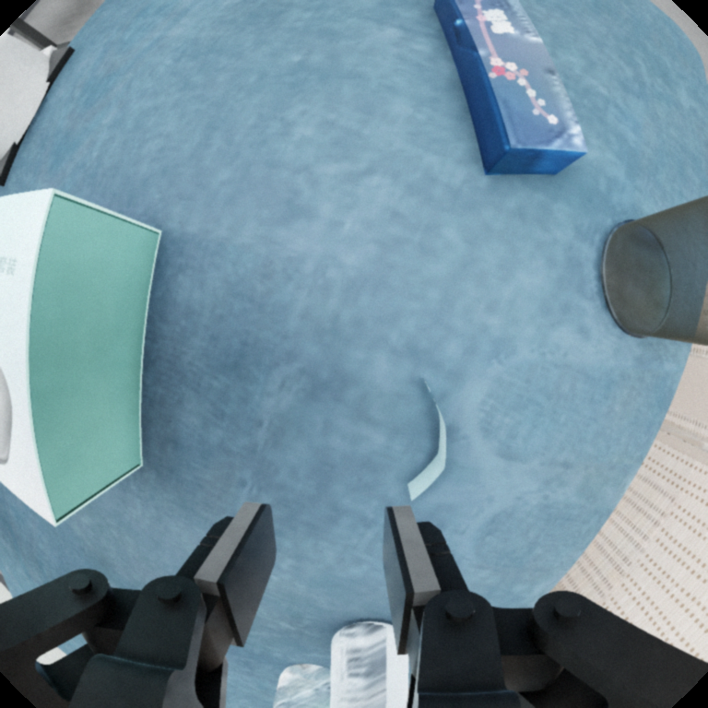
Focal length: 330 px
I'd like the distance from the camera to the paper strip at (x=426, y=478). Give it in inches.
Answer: ~7.0 in
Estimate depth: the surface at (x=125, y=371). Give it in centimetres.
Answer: ~16.7 cm
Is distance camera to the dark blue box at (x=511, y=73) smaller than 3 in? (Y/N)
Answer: N
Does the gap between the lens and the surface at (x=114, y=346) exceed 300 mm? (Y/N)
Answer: N
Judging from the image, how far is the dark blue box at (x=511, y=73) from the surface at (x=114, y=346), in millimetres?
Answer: ~271 mm
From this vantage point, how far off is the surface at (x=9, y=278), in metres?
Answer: ~0.085 m
